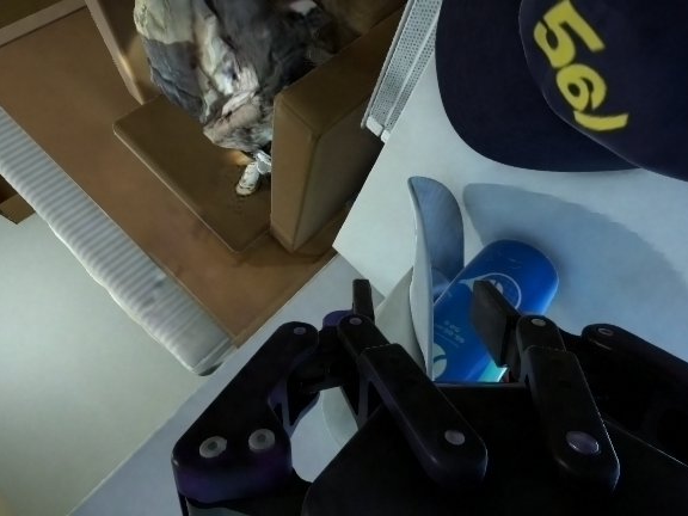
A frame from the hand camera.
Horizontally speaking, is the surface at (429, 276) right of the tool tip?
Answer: yes
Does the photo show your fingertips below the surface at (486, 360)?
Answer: no
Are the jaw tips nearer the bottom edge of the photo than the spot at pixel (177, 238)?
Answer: yes
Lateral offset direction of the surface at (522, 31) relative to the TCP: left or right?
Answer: right
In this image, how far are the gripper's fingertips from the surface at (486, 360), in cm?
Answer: about 13 cm
